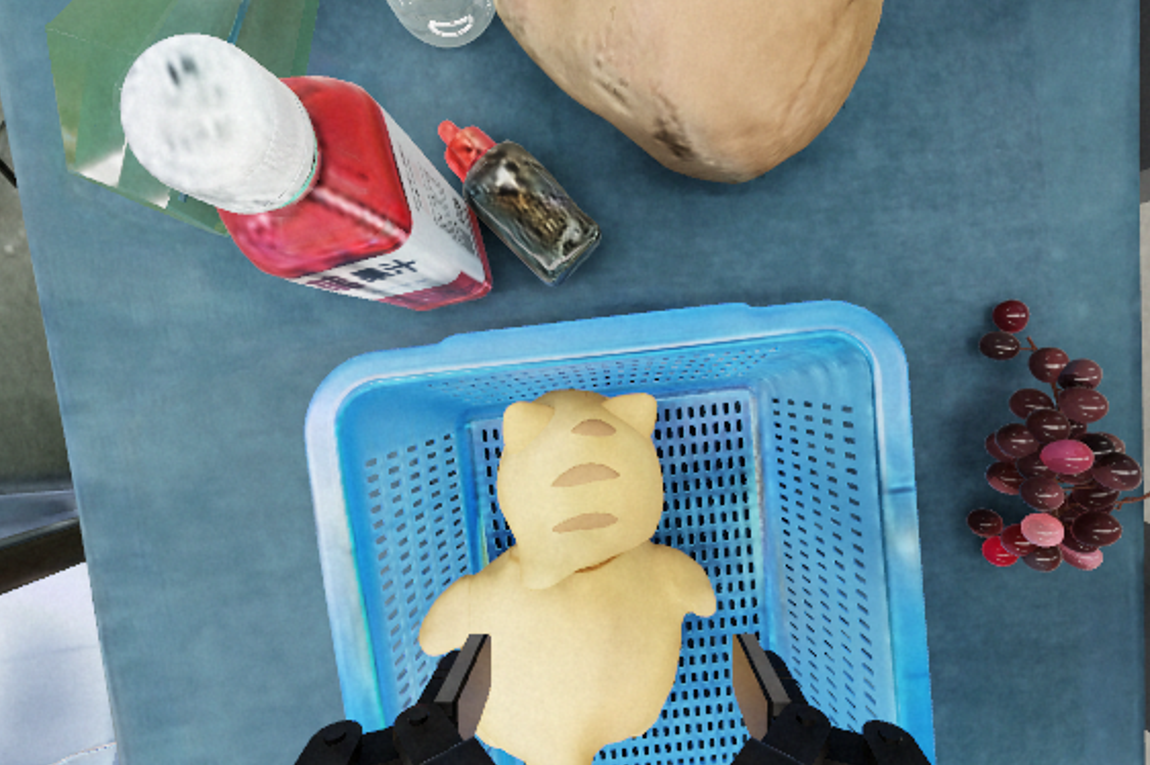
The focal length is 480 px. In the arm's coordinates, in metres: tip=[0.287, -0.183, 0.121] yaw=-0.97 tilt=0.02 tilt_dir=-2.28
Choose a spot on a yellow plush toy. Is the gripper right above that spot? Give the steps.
Yellow plush toy: pixel (580, 665)
Spot straight below the gripper: (610, 560)
Error right in the picture ~ -0.014 m
Error up in the picture ~ -0.036 m
Picture right, in the arm's axes = (cos(yaw), sin(yaw)) = (cos(-0.97), sin(-0.97)) = (0.565, -0.825)
Picture up, in the arm's axes = (-sin(yaw), cos(yaw)) = (0.825, 0.565)
Move = error right * picture right + error up * picture up = -0.014 * (0.565, -0.825) + (-0.036) * (0.825, 0.565) = (-0.038, -0.009) m
New position = tip + move = (0.287, -0.183) + (-0.038, -0.009) = (0.249, -0.192) m
Length of the move = sqrt((-0.038)**2 + (-0.009)**2) = 0.039 m
Lined up (within 0.02 m)? 0.039 >= 0.02, so no
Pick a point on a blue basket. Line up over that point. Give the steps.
Blue basket: pixel (373, 408)
Spot straight below the gripper: (610, 560)
Error right in the picture ~ -0.110 m
Error up in the picture ~ 0.083 m
Picture right, in the arm's axes = (cos(yaw), sin(yaw)) = (cos(-0.97), sin(-0.97)) = (0.565, -0.825)
Picture up, in the arm's axes = (-sin(yaw), cos(yaw)) = (0.825, 0.565)
Move = error right * picture right + error up * picture up = -0.110 * (0.565, -0.825) + 0.083 * (0.825, 0.565) = (0.006, 0.138) m
New position = tip + move = (0.287, -0.183) + (0.006, 0.138) = (0.293, -0.045) m
Length of the move = sqrt(0.006**2 + 0.138**2) = 0.138 m
Lined up before moving (within 0.02 m)? 0.138 >= 0.02, so no
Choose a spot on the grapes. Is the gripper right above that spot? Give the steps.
Grapes: pixel (1056, 444)
Spot straight below the gripper: (610, 560)
Error right in the picture ~ 0.235 m
Error up in the picture ~ 0.060 m
Picture right, in the arm's axes = (cos(yaw), sin(yaw)) = (cos(-0.97), sin(-0.97)) = (0.565, -0.825)
Picture up, in the arm's axes = (-sin(yaw), cos(yaw)) = (0.825, 0.565)
Move = error right * picture right + error up * picture up = 0.235 * (0.565, -0.825) + 0.060 * (0.825, 0.565) = (0.182, -0.160) m
New position = tip + move = (0.287, -0.183) + (0.182, -0.160) = (0.469, -0.343) m
Length of the move = sqrt(0.182**2 + (-0.160)**2) = 0.242 m
Lined up (within 0.02 m)? 0.242 >= 0.02, so no
